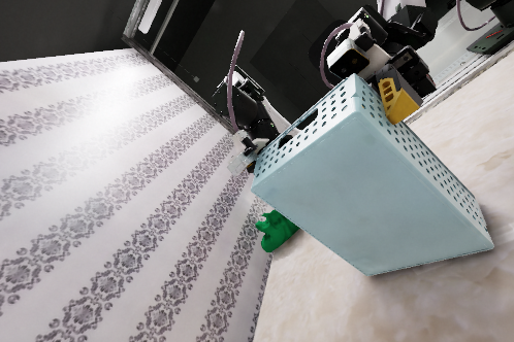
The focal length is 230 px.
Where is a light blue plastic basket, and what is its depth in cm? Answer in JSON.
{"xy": [363, 194], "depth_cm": 29.7}
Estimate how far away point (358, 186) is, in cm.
29.1
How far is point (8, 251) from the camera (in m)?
0.43
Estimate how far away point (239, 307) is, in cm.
65.0
